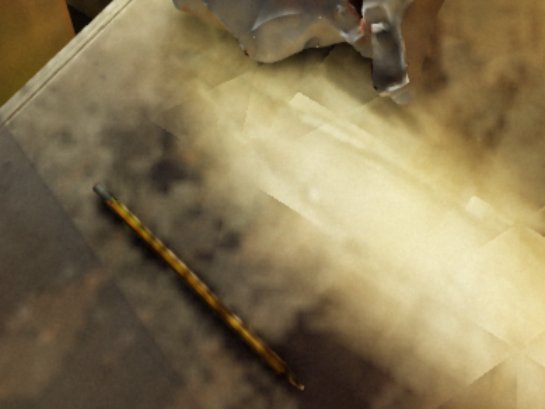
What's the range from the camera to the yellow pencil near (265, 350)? about 0.414 m
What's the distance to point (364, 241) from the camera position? about 0.459 m
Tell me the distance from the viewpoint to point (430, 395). about 0.419 m
